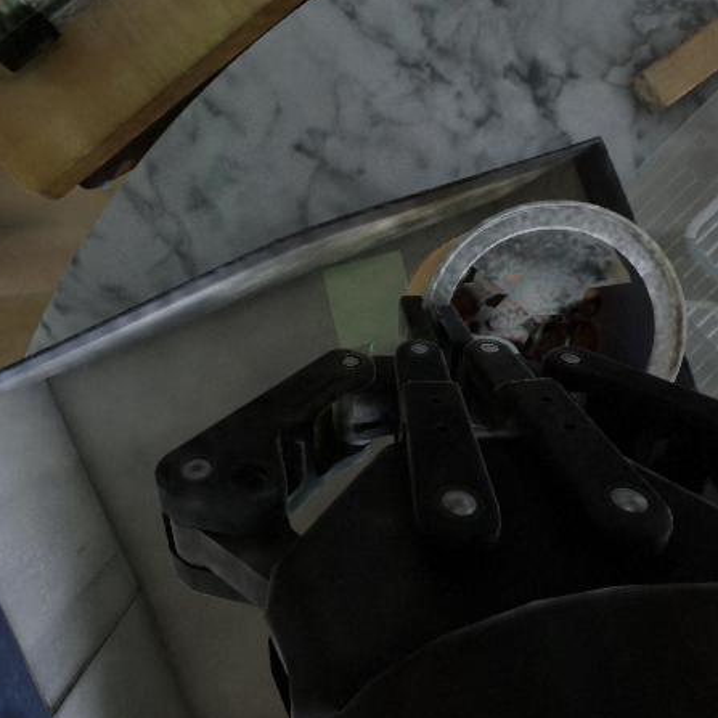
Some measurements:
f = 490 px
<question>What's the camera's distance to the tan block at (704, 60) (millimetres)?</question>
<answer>286</answer>
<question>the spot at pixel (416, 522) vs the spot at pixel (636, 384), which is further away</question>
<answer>spot at pixel (636, 384)</answer>
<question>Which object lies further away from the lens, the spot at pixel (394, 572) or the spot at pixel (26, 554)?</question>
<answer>spot at pixel (26, 554)</answer>
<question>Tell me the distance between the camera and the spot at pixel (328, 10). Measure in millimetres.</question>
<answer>282</answer>
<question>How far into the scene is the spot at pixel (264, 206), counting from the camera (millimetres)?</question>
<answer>294</answer>
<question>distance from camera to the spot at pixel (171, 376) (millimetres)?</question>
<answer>301</answer>
